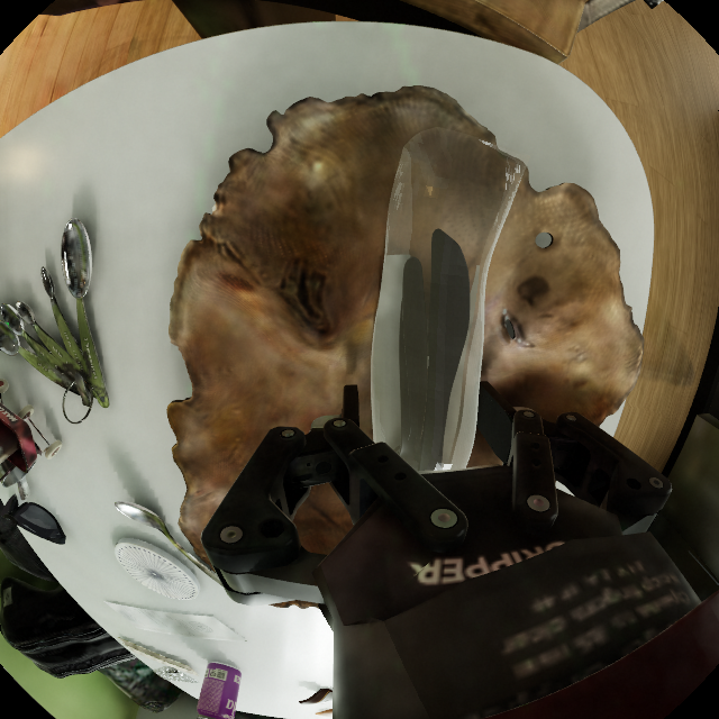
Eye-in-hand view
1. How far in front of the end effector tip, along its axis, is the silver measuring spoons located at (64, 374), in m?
It's 0.014 meters.
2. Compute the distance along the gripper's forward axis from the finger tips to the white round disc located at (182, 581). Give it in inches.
About 0.3 inches.
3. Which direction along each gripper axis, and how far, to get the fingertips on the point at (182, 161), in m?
The gripper should go 0.127 meters left, 0.131 meters up and 0.018 meters forward.
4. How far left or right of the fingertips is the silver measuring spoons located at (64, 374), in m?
0.250 meters left, more or less.
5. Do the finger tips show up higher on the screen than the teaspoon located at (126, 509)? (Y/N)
Y.
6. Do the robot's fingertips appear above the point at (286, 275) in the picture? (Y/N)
N.
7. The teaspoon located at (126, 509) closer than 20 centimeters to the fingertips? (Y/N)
N.
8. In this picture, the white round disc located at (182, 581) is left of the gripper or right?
I'd say left.
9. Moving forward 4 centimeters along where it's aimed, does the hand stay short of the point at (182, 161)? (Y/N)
N.
